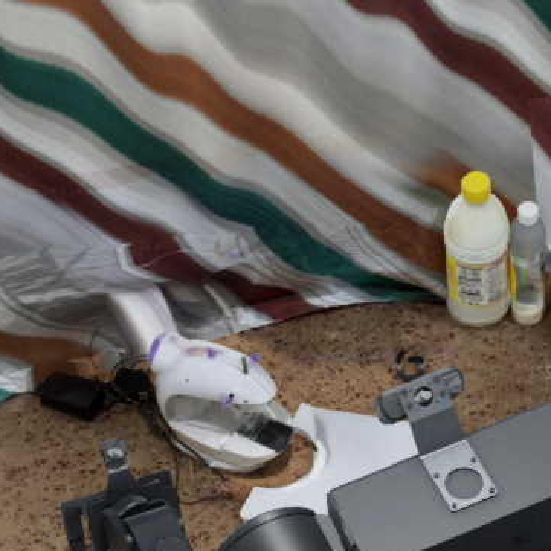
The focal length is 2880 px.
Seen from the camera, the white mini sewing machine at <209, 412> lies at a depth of 378 cm.
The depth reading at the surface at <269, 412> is 376 cm.
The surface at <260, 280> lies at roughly 392 cm from the camera.
